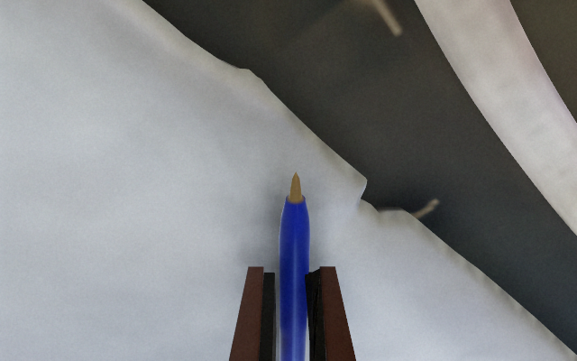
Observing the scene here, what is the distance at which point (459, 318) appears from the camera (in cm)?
16.4

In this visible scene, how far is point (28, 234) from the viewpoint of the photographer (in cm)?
13.4

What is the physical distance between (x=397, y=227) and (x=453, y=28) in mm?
58

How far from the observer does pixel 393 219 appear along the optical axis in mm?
143

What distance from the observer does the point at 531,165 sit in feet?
0.474

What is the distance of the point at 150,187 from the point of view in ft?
0.413

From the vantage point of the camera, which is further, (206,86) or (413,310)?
(413,310)

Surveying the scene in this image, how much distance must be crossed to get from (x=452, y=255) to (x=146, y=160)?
0.099 metres

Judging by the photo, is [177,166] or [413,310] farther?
[413,310]

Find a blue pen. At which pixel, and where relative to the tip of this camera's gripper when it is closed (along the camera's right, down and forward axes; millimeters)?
[290, 294], offset (0, -4, -6)

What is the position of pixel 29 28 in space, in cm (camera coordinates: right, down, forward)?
(-5.5, -3.2, 10.1)

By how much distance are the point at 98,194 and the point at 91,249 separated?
2.1 cm

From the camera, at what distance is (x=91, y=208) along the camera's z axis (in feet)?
0.425

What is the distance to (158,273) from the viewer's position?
14.4 cm

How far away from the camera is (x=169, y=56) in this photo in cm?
11.0

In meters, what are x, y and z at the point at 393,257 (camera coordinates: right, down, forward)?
(0.032, 0.024, 0.146)
